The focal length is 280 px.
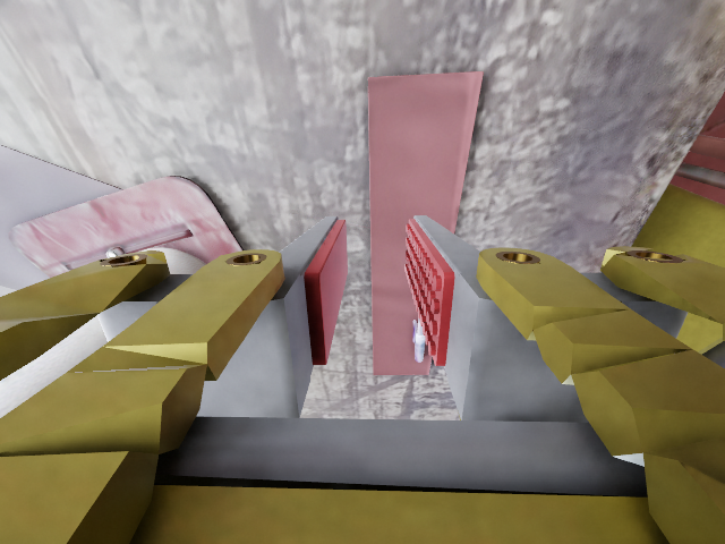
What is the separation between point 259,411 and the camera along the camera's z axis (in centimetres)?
4.8

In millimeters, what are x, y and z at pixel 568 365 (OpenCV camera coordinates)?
(17, 8, 23)

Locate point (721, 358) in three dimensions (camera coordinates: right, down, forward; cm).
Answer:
(31.1, 7.5, 24.6)

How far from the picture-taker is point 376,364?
335mm

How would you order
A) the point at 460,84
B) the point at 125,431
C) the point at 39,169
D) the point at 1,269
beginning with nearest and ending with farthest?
the point at 125,431 → the point at 460,84 → the point at 39,169 → the point at 1,269

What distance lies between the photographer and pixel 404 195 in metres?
0.213

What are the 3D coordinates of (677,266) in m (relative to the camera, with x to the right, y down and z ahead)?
(0.042, -0.001, 0.038)

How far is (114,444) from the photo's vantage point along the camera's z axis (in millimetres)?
17

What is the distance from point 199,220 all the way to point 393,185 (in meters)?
0.156

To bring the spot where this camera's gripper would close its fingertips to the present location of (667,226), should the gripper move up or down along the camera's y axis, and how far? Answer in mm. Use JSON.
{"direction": "up", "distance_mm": 40}

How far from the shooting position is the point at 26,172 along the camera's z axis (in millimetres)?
213

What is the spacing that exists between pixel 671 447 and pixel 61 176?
32.5 centimetres

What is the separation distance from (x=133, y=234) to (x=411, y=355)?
0.292 metres

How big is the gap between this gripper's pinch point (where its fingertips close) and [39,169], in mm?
276

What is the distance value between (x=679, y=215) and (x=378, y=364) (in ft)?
1.166

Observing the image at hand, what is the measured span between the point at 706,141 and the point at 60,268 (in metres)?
1.175

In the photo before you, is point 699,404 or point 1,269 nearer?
point 699,404

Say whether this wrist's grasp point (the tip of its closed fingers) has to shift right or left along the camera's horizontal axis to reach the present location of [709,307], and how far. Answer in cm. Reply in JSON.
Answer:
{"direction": "right", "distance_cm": 3.3}

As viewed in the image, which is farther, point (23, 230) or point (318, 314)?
point (23, 230)

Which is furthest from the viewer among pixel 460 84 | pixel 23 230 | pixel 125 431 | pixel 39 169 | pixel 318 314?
pixel 23 230

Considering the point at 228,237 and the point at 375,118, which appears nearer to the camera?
the point at 375,118

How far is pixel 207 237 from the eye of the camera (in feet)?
0.777

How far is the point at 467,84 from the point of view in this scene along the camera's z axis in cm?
17.1

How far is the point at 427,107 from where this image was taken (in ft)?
0.586

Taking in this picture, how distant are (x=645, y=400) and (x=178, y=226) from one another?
0.276 meters

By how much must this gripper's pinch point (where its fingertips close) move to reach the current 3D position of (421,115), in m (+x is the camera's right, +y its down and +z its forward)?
(0.033, -0.091, 0.075)

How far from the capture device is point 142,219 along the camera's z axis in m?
0.230
